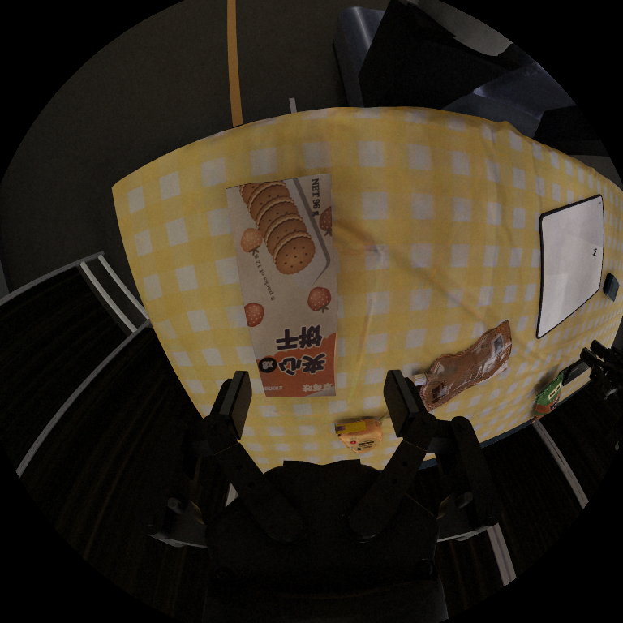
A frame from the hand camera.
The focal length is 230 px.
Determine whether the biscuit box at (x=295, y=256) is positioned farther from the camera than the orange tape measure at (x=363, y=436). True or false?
False
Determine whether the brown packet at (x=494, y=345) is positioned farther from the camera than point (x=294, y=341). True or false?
True
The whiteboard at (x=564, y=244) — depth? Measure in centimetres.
Depth: 20.6 cm.
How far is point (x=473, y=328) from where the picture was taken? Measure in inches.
Approximately 10.7 in.
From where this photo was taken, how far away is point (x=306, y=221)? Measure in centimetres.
It's roughly 17.0 cm from the lens.
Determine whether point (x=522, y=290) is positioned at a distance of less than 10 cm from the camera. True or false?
False
